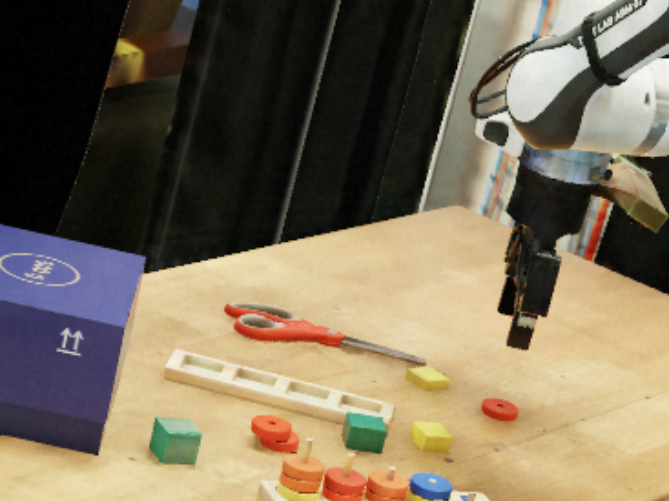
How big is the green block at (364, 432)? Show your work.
Actual size: about 4.0 cm
Edge pixels: (342, 429), (386, 436)
Size in the image = sqrt((386 - 342)^2 + (436 - 429)^2) = 45 px
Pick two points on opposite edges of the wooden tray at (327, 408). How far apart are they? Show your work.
Actual size: about 21.3 cm
Edge pixels: (168, 363), (391, 420)
Size in the image = sqrt((391 - 168)^2 + (420 - 363)^2) = 230 px
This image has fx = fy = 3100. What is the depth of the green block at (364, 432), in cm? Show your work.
Depth = focal length * actual size / size in the image = 3100 * 4.0 / 45 = 275.6 cm
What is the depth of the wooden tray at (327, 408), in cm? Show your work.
Depth = focal length * actual size / size in the image = 3100 * 21.3 / 230 = 287.1 cm
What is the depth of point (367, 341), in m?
3.085
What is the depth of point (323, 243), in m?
3.348
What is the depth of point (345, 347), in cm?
305.5
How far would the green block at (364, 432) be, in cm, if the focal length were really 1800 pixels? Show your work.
Depth = focal length * actual size / size in the image = 1800 * 4.0 / 45 = 160.0 cm
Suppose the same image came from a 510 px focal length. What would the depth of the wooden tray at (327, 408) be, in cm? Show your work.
Depth = focal length * actual size / size in the image = 510 * 21.3 / 230 = 47.2 cm
